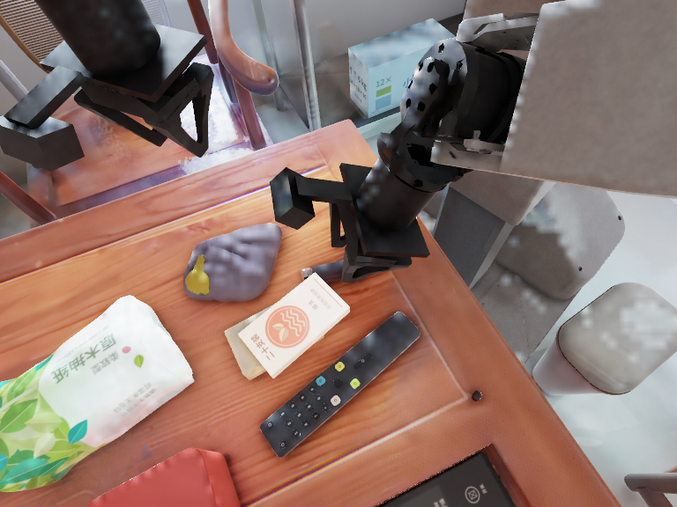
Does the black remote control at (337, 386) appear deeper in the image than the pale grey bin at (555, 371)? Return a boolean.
False

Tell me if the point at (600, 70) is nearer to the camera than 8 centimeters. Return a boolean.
False

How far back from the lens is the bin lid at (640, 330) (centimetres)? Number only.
80.2

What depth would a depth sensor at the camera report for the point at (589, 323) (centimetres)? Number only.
81.7

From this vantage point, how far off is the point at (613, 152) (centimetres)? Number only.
18.5

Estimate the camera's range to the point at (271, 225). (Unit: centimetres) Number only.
46.3

